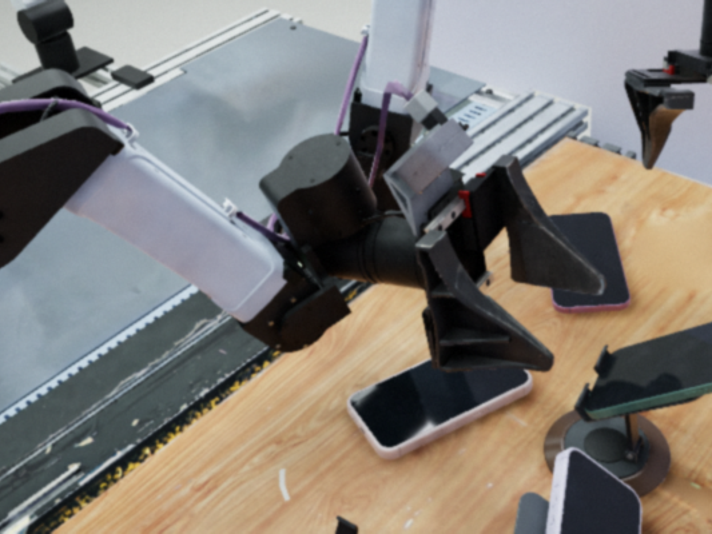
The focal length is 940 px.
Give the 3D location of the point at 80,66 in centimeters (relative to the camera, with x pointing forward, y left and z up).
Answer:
(139.7, 40.8, 29.8)

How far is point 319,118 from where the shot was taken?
1198 mm

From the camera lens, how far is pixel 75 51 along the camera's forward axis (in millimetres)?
1383

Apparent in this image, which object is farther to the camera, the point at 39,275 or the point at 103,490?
the point at 39,275

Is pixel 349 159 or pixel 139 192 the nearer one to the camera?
pixel 139 192

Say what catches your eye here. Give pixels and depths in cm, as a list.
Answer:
- black phone (656, 373): 64.5 cm
- pink edged phone (420, 395): 78.6 cm

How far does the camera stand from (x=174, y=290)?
3.135 feet

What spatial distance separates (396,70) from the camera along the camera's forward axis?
0.86 m

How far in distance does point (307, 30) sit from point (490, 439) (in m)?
0.84

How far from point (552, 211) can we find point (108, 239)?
1.587 ft

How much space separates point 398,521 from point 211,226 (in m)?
0.26

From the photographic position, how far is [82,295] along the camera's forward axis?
0.97 m

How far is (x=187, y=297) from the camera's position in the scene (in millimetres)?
948

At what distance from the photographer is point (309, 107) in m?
1.22

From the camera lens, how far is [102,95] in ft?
4.37

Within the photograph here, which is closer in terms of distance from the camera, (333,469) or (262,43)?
(333,469)

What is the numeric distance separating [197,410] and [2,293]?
11.66 inches

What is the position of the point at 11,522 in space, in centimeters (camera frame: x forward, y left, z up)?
(75.9, 27.7, -20.6)
